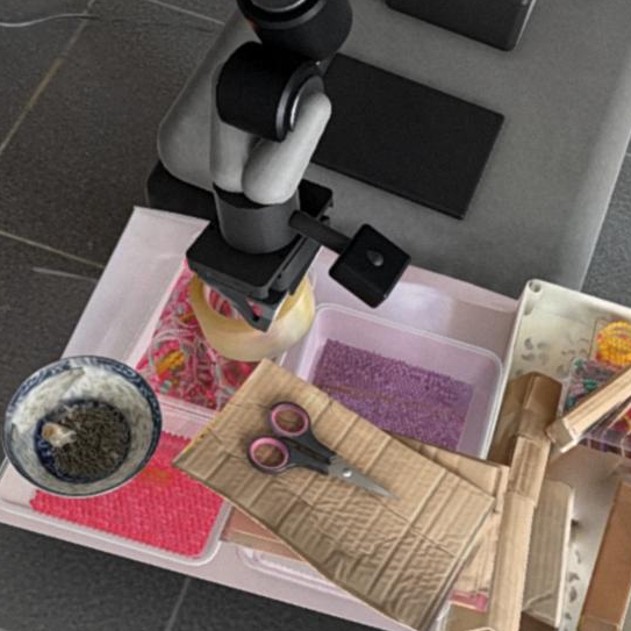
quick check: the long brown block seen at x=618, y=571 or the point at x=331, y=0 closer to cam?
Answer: point at x=331, y=0
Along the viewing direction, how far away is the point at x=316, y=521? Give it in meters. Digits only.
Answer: 0.831
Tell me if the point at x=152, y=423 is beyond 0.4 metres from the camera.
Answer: Yes
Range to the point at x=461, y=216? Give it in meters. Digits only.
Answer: 1.124
